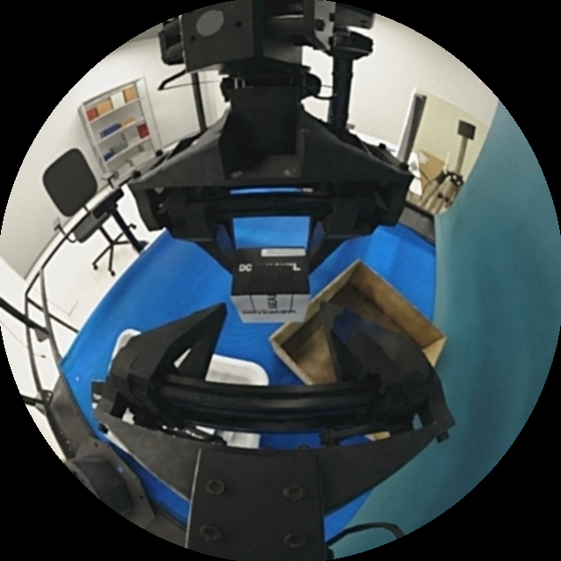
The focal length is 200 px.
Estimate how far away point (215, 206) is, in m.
0.092
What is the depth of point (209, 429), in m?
0.154
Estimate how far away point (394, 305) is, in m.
0.314
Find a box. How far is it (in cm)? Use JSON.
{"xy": [259, 295], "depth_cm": 13.8}
